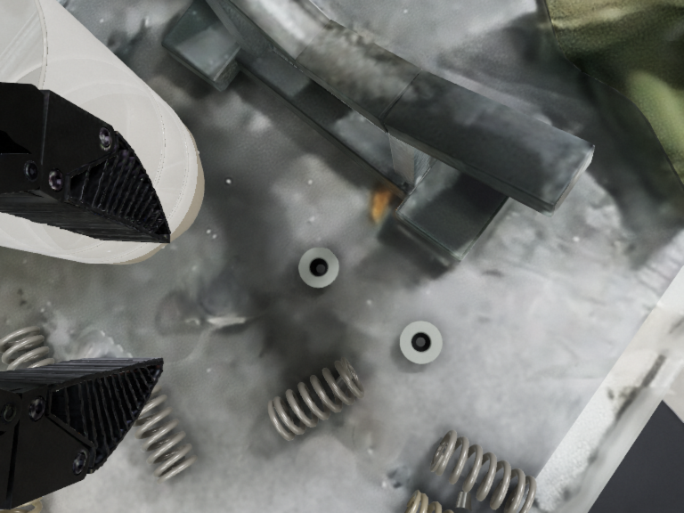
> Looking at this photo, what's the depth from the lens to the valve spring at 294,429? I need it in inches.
11.9 inches
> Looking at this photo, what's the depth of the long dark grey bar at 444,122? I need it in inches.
8.3 inches
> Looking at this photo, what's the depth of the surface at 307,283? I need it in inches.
12.9 inches
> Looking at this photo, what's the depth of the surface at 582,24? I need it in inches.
11.0 inches
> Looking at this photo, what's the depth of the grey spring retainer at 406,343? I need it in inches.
12.4 inches
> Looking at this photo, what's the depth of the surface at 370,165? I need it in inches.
12.8 inches
